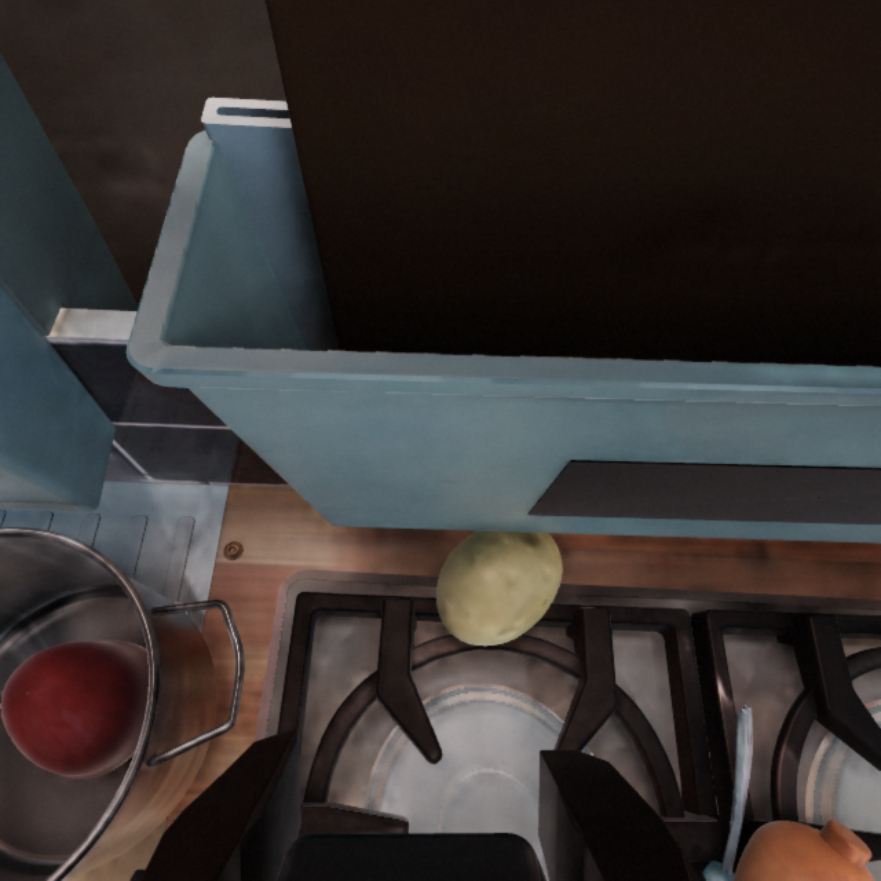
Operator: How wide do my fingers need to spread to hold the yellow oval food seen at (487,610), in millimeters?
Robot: 37 mm
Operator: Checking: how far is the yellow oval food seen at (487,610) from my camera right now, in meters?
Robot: 0.175 m
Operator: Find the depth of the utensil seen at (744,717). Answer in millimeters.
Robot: 168 mm
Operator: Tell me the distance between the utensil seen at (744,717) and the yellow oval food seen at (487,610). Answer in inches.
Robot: 3.0 in
